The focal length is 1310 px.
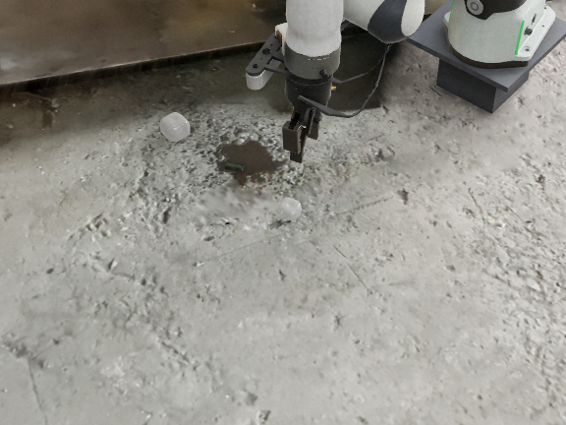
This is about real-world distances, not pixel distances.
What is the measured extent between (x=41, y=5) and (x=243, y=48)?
0.43 meters

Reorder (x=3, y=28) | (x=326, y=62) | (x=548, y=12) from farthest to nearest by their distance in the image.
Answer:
(x=3, y=28) → (x=548, y=12) → (x=326, y=62)

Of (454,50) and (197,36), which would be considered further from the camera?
(197,36)

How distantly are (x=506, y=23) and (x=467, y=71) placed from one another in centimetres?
12.1

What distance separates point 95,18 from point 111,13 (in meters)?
0.04

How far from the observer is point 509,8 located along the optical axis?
2311mm

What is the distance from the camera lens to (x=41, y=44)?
8.539ft

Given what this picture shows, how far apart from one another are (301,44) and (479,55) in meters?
0.50

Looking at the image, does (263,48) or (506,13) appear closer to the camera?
(263,48)

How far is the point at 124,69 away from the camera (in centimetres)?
256.8

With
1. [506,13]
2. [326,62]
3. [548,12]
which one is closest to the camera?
[326,62]

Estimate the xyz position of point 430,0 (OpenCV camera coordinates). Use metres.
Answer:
(0.307, -0.440, 2.714)

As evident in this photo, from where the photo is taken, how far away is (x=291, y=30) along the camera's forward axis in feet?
6.58

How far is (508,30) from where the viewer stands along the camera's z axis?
234.3cm

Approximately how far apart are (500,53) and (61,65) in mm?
847

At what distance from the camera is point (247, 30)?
2641 mm

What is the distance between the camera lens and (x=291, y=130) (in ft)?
6.86

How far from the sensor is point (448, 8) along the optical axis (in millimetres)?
2515

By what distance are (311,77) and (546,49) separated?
60.1 cm

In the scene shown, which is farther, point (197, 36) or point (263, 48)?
point (197, 36)

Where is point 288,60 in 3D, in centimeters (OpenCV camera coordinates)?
(0.8, -23.7, 204.6)

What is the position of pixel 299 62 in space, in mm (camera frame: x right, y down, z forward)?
(25, -232, 2028)

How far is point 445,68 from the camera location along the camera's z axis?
8.243 feet
